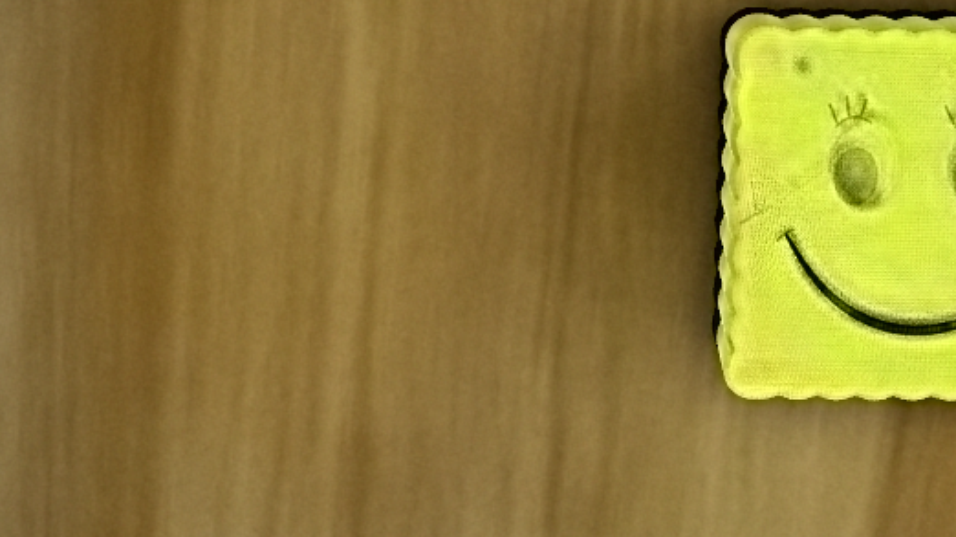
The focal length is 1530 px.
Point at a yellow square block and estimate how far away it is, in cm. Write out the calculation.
Position in the image: (843, 250)
Edges: (918, 399), (924, 13)
Apparent size = √((924 − 918)² + (399 − 13)²) = 386 px
Actual size ≈ 5.1 cm
Distance = focal length × actual size / apparent size = 1530 × 5.1 / 386 = 20.2 cm
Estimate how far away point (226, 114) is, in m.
0.214
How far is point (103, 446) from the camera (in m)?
0.226
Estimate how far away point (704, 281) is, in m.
0.222
